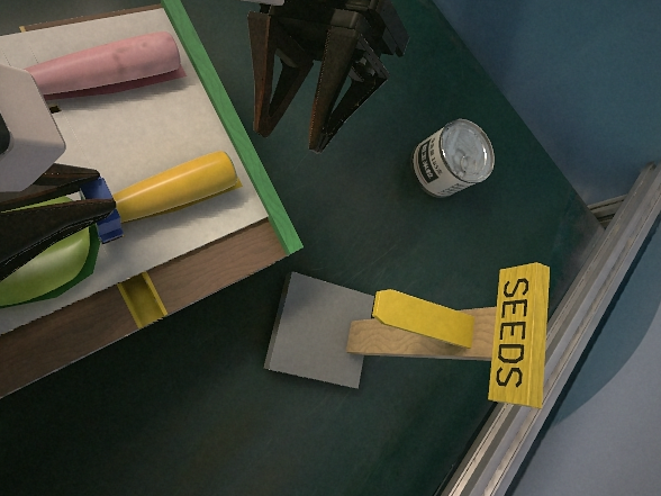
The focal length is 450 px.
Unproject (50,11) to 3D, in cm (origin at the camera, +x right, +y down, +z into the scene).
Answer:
(-24.7, -20.8, 39.7)

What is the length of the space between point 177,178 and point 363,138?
26.1 centimetres

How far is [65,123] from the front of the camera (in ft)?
0.994

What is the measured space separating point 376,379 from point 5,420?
0.309 m

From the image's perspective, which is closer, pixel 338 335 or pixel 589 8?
pixel 338 335

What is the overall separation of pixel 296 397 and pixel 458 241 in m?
0.261

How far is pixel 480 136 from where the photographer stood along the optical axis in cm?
50.7

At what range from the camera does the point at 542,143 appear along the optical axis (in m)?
0.696

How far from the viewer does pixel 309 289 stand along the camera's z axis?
0.427m

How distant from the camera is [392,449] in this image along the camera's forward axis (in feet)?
1.479

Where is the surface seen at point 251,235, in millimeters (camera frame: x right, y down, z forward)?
(-60, -9, 345)

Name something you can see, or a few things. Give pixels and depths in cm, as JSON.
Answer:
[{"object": "green toy trowel", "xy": [195, 181], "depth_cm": 30.5}, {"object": "round food tin", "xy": [438, 173], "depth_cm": 49.3}, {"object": "toy fork", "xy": [126, 56], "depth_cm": 30.2}, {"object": "clip", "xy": [111, 231], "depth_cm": 28.3}, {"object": "sign stand", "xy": [338, 324], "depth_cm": 43.2}]

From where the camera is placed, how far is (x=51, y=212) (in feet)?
0.695

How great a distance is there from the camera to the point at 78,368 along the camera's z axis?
356mm

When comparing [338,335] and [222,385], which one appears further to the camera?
[338,335]

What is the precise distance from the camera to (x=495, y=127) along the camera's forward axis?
59.8 centimetres

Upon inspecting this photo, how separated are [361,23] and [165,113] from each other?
156 millimetres

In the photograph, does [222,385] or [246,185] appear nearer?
[246,185]
